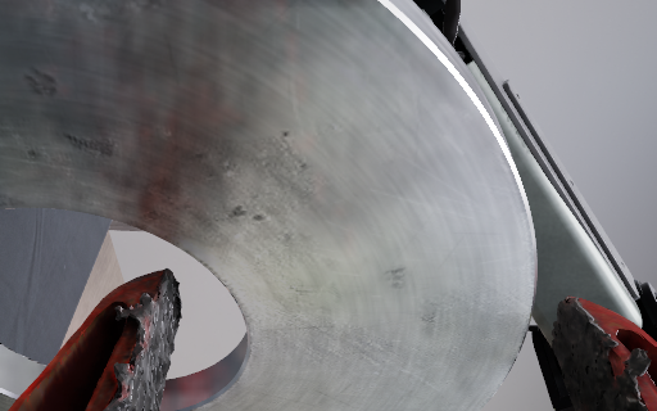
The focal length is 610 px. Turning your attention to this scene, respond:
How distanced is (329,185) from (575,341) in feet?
0.15

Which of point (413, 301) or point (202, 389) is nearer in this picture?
point (413, 301)

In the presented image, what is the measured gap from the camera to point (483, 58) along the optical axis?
0.46 metres

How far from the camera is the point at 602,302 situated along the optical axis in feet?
1.60

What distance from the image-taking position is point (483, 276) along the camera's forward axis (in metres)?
0.09

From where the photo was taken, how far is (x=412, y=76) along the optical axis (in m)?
0.07

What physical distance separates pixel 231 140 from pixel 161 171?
0.40 inches

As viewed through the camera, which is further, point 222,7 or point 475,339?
point 475,339

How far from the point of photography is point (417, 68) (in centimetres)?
6.4

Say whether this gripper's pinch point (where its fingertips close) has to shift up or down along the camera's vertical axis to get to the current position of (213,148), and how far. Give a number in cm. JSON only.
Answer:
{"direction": "up", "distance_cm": 2.6}

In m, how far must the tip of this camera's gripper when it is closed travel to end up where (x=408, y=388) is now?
0.01

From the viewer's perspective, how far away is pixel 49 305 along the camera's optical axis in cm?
40.9

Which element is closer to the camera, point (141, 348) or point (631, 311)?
point (141, 348)

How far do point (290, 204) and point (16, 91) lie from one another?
0.110 feet

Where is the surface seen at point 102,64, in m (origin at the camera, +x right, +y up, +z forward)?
(-0.024, 0.015, 0.064)

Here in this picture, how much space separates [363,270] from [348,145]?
0.069 feet

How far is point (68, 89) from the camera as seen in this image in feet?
0.22

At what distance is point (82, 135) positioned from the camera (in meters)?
0.07

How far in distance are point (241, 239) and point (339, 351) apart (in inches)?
1.09

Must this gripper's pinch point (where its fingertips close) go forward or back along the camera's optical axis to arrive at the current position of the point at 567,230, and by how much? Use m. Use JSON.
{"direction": "forward", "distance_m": 0.376}

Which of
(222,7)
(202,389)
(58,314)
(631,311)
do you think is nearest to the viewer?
(222,7)

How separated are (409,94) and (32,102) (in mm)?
42

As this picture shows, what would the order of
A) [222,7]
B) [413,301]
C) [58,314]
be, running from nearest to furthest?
[222,7] < [413,301] < [58,314]

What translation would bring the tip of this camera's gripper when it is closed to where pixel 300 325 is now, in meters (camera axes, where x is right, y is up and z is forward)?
(-0.011, 0.001, -0.008)

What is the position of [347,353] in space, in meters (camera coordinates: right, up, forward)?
(0.003, -0.024, 0.097)

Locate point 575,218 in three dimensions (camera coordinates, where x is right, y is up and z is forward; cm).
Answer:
(19.4, -1.1, 47.6)

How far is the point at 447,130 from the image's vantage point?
6.9cm
